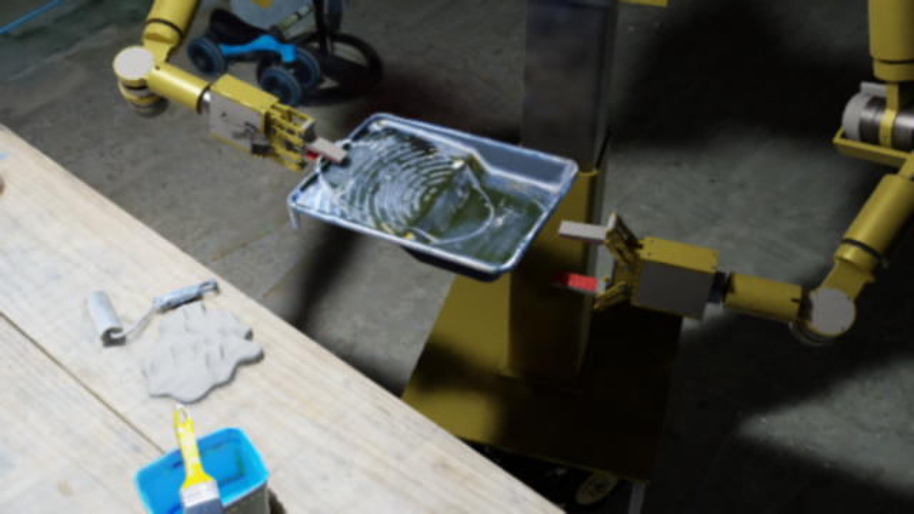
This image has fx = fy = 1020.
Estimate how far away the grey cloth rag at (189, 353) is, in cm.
147.9
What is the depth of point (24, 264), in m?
1.672
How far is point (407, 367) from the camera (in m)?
2.422
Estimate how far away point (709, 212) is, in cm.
285.3
